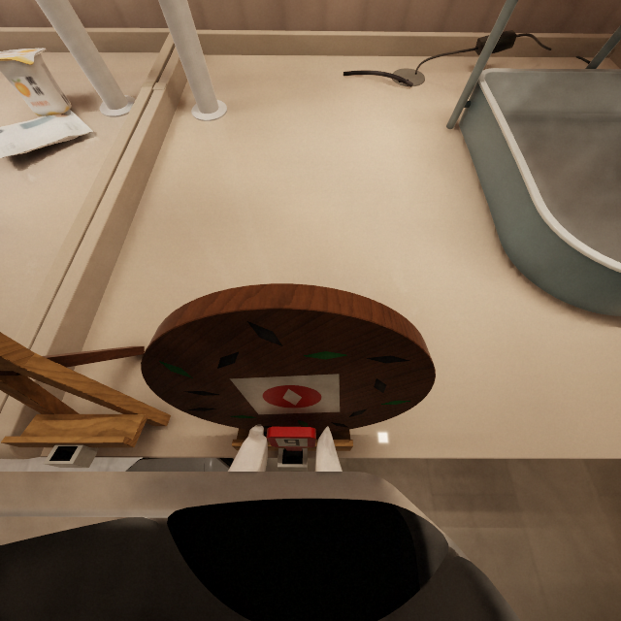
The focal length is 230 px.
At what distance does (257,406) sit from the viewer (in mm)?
128

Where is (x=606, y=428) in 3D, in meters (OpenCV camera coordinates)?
(0.259, 0.103, 0.203)

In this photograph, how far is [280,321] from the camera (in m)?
0.073

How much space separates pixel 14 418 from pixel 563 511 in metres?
1.535

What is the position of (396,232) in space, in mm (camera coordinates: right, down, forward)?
(106, -96, 287)

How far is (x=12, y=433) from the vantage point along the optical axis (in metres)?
0.175

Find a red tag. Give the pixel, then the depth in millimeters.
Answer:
(290, 439), 123 millimeters

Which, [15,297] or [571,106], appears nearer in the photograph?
[15,297]

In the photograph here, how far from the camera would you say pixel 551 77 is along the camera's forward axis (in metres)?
0.328

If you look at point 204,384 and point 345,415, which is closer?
point 204,384

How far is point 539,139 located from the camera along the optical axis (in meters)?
0.349

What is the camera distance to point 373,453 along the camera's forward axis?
195mm

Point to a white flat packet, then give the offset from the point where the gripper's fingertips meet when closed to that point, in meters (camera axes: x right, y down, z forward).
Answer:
[29, 135], offset (-0.390, -0.322, 0.194)

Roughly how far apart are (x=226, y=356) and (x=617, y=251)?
0.436 meters

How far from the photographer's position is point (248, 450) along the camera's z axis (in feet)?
0.383

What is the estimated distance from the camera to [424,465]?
938 mm

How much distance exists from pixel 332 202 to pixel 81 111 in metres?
0.446

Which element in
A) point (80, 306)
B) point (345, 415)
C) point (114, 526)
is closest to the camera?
point (114, 526)

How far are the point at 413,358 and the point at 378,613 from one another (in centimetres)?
8.1
